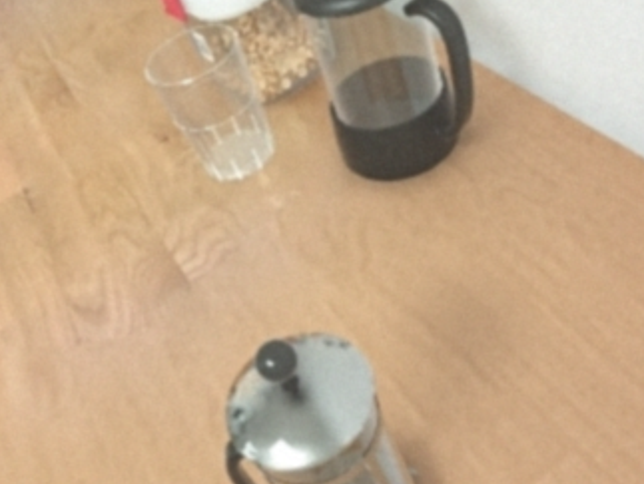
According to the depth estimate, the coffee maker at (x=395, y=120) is 613 mm from the camera.
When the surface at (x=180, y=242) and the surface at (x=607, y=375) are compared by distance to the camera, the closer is the surface at (x=607, y=375).
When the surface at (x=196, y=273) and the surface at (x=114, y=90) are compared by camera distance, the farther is the surface at (x=114, y=90).
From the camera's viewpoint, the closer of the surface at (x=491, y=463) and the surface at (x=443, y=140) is the surface at (x=491, y=463).
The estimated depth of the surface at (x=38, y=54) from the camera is 1042 mm.
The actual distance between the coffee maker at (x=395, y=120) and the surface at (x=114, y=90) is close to 441 mm.
